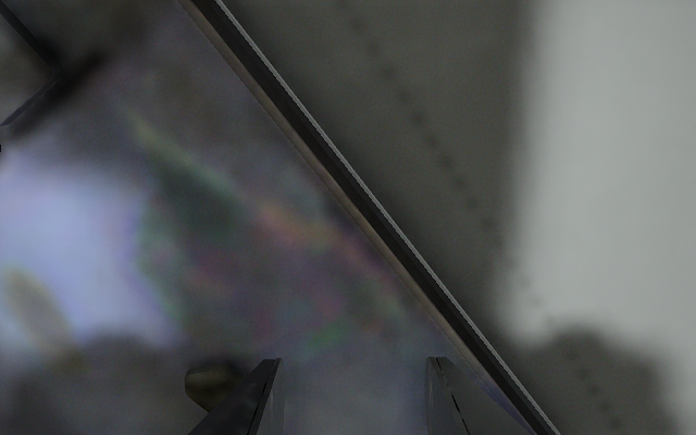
From the lens, point 630,389 is about 8.7cm away.
The camera sees point 612,375 at a depth of 8.7cm.
In the real scene, point 170,281 and point 32,212 are separated by 1.9cm, point to point.
From the viewpoint of this photo, point 160,404 is 8.5cm away.
The estimated distance from point 630,389 to point 612,375 is 0.4cm.
Seen from the camera, point 574,401 lies at a depth of 8.8cm.
The direct distance between point 574,401 and point 358,392 works out to 3.1cm.
